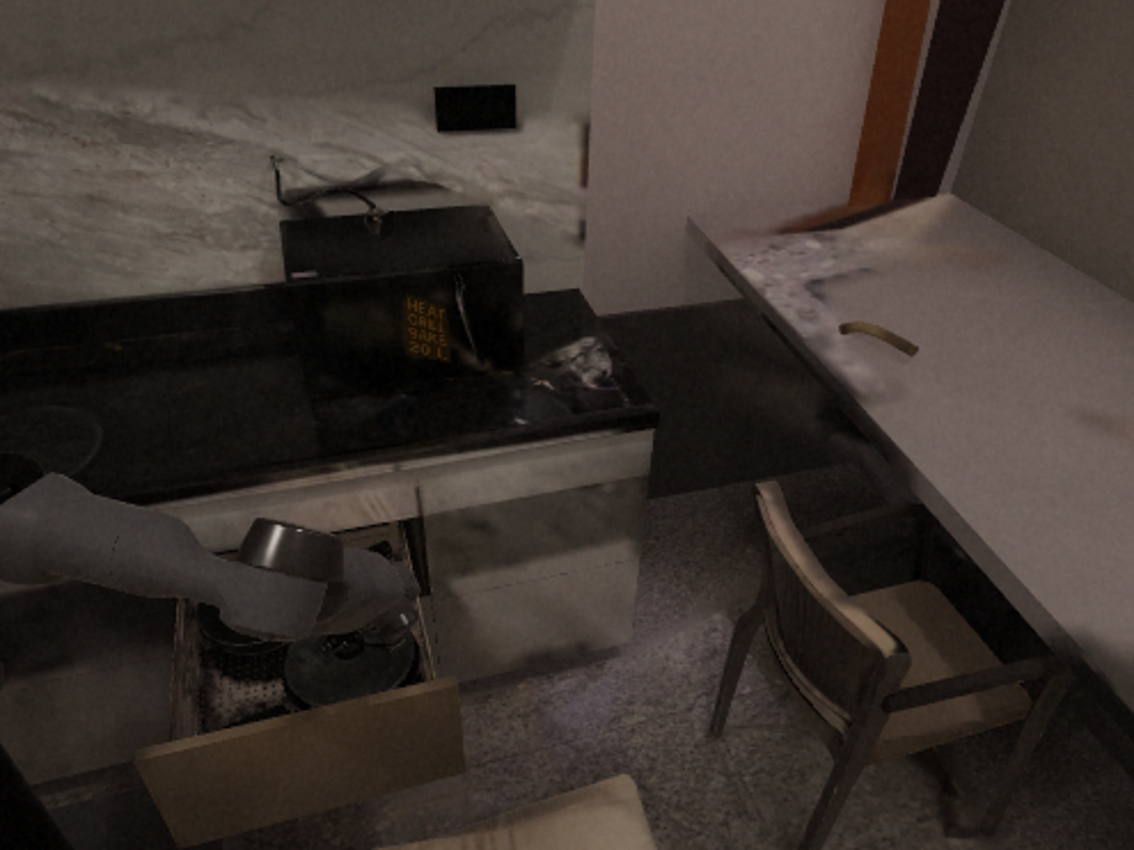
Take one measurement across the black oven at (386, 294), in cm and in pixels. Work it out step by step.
Real size ~ 43.4 cm
Opposite edges: (291, 308), (524, 276)
Apparent size = sqrt((524 - 291)**2 + (308 - 276)**2) = 235 px
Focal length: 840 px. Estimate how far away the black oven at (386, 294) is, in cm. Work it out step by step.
Distance from the camera = focal length * real size / apparent size = 840 * 43.4 / 235 = 155.1 cm
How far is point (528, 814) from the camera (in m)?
1.207
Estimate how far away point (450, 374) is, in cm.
170.6
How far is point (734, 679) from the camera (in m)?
1.856
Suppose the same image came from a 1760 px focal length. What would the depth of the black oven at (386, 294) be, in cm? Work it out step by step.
Distance from the camera = focal length * real size / apparent size = 1760 * 43.4 / 235 = 325.0 cm
